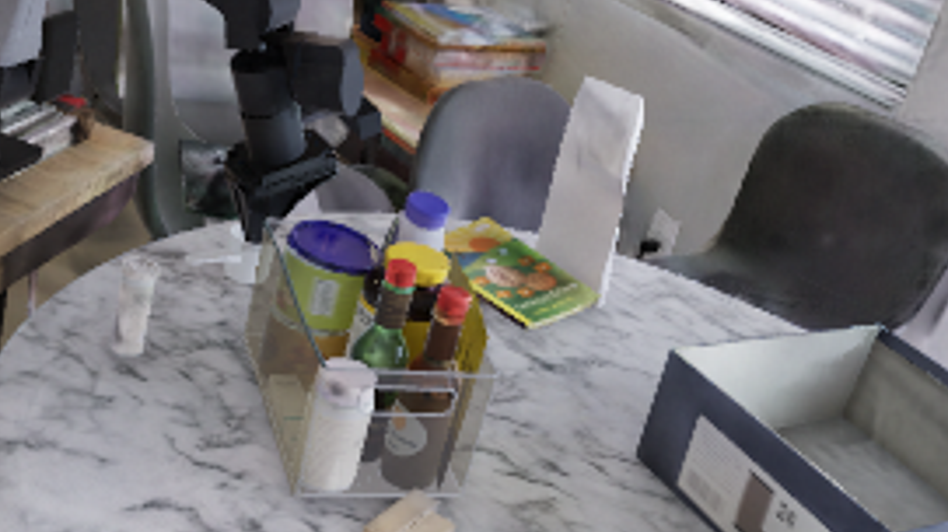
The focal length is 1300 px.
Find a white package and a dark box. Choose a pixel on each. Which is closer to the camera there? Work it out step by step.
White package: at (613, 145), depth ~ 144.0 cm
Dark box: at (872, 526), depth ~ 100.4 cm
Depths: 100.4 < 144.0
Answer: dark box
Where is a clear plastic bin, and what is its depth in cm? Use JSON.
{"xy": [358, 435], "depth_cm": 102.5}
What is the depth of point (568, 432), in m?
1.232
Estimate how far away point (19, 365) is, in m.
1.107
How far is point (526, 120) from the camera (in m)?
2.058
